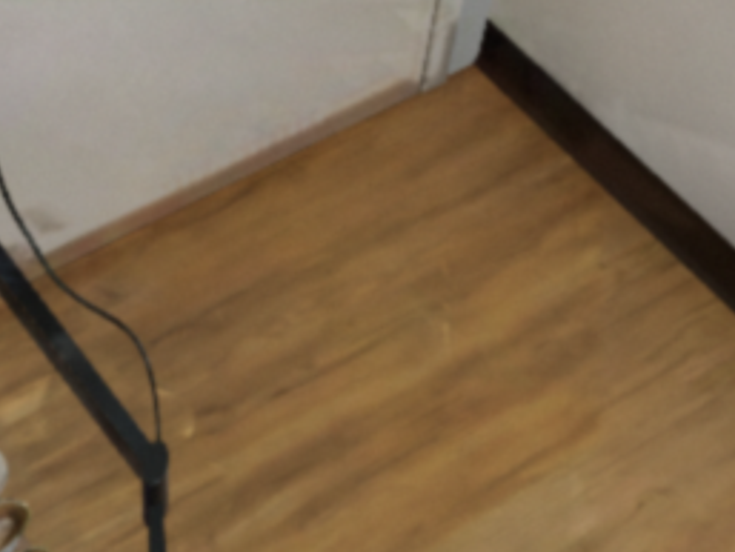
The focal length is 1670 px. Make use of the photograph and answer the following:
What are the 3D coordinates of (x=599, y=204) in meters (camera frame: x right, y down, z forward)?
(0.362, -0.113, 2.688)

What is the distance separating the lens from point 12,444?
229.8 centimetres

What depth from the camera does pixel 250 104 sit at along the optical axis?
2.502 meters

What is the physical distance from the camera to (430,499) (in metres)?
2.323

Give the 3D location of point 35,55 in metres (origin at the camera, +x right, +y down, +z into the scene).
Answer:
(-0.426, -0.284, 2.121)

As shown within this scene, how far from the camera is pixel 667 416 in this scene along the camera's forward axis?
245.3 centimetres

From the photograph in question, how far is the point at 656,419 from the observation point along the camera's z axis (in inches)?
96.36

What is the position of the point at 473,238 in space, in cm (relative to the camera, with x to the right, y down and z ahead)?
(16.2, -5.8, 261.7)

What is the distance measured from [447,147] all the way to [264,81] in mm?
382

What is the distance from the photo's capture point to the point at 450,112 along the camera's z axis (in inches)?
109.35

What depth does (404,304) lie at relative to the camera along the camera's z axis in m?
2.524

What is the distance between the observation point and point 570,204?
268.2 cm

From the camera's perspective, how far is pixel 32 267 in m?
2.441
